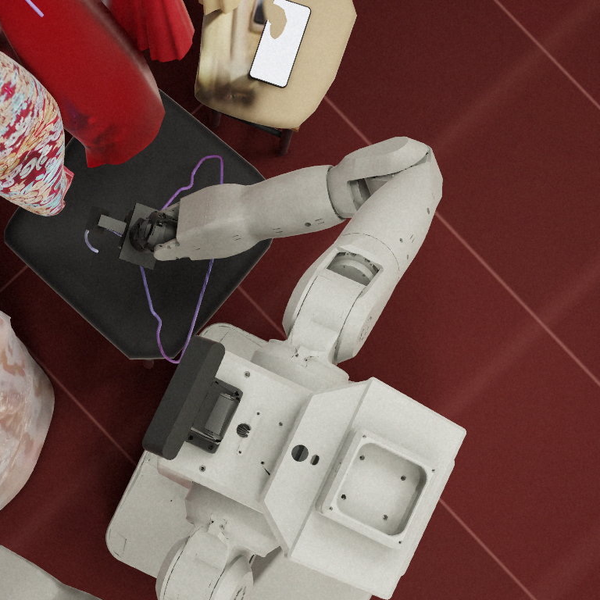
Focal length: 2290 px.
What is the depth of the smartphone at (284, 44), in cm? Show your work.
True size ≈ 7.5 cm
Endpoints: (261, 36), (299, 49)
Apparent size = √((299 - 261)² + (49 - 36)²) = 40 px
Depth = focal length × true size / apparent size = 2290 × 7.5 / 40 = 429.4 cm
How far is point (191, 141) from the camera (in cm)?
423.7
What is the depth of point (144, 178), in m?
4.22
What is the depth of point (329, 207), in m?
3.71
